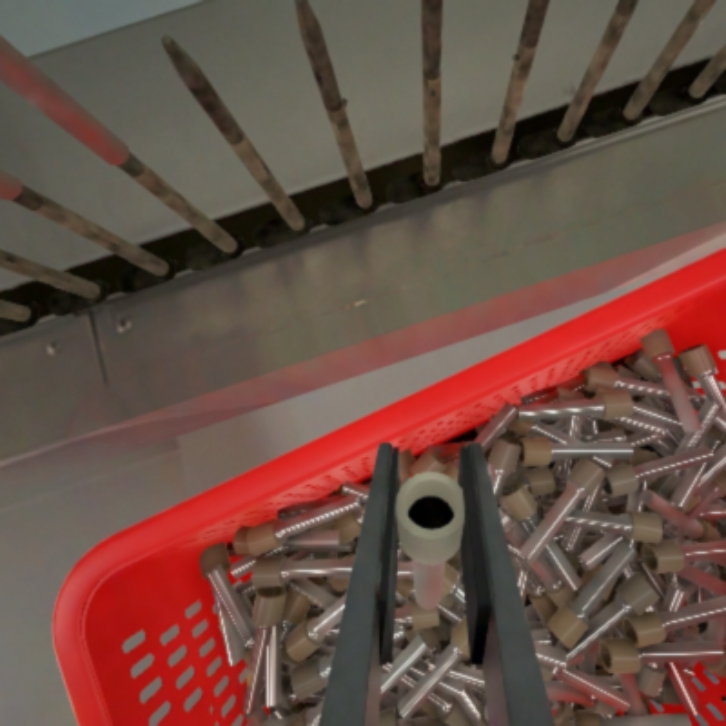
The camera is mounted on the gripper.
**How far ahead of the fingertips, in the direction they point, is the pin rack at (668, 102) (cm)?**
It's 25.2 centimetres.

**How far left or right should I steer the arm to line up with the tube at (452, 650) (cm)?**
2.0 centimetres to the right.

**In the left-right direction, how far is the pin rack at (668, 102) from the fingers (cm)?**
I'd say 17.8 centimetres to the right.

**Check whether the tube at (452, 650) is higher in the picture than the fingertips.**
No.

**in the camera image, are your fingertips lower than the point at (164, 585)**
No.

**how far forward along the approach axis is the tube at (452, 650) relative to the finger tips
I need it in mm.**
51 millimetres or so.

